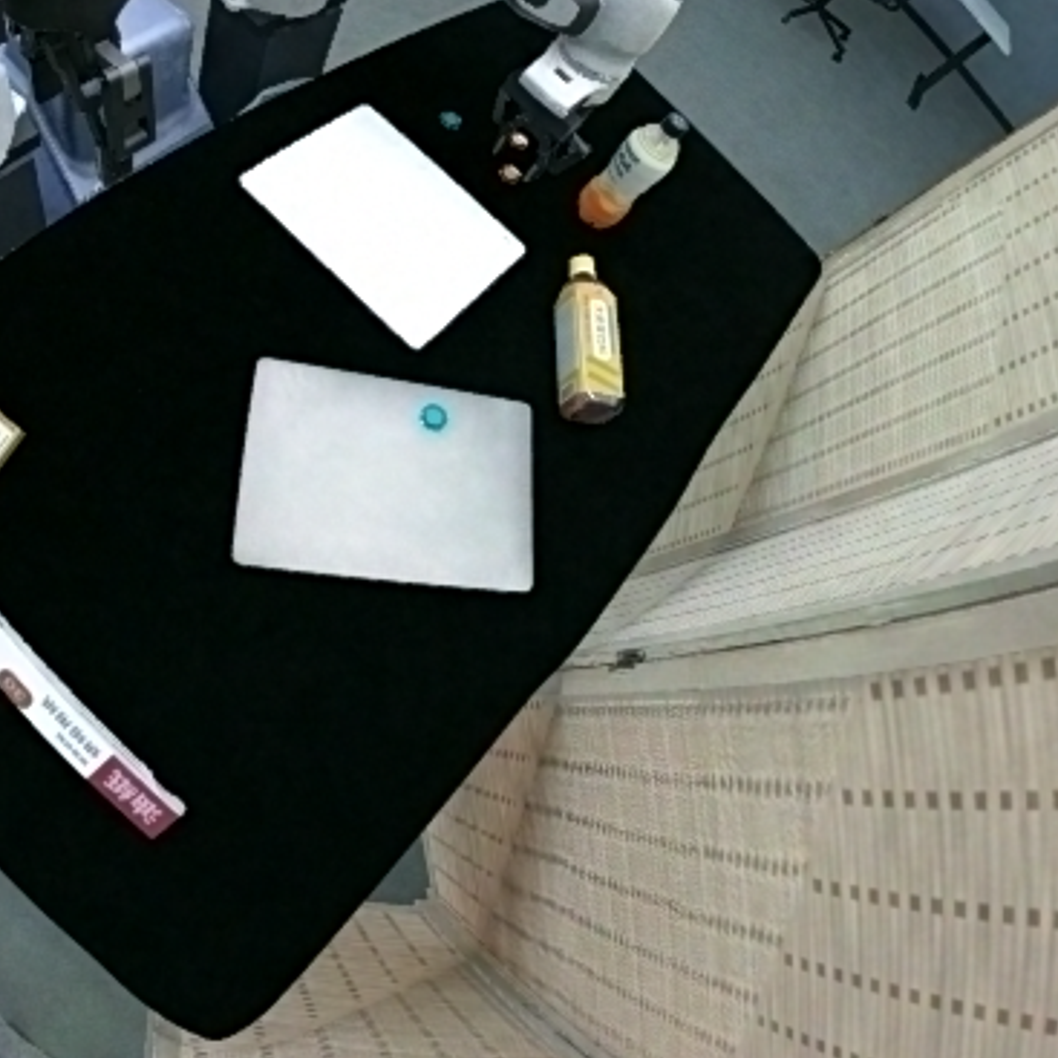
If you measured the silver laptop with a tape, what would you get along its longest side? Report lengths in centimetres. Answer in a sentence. The longest measurement of the silver laptop is around 29.8 centimetres.
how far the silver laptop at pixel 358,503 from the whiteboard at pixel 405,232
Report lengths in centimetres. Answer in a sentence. In the real scene, the silver laptop at pixel 358,503 and the whiteboard at pixel 405,232 are separated by 33.5 centimetres, point to point.
